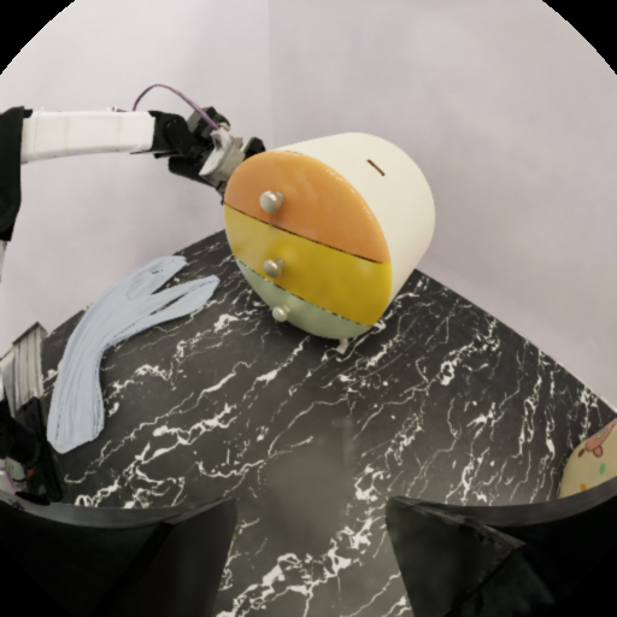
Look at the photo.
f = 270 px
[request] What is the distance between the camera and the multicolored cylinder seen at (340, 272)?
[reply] The multicolored cylinder seen at (340, 272) lies at roughly 24.9 cm from the camera.
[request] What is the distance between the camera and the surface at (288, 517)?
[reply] The surface at (288, 517) lies at roughly 22.0 cm from the camera.
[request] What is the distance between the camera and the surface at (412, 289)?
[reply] The surface at (412, 289) lies at roughly 45.9 cm from the camera.
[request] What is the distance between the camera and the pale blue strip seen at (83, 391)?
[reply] The pale blue strip seen at (83, 391) lies at roughly 27.7 cm from the camera.
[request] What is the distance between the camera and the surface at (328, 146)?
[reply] The surface at (328, 146) lies at roughly 23.2 cm from the camera.
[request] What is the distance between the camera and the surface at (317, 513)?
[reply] The surface at (317, 513) lies at roughly 22.4 cm from the camera.
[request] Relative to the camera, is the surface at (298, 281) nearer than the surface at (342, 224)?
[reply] No
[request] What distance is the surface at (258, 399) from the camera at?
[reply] The surface at (258, 399) has a depth from the camera of 31.8 cm.
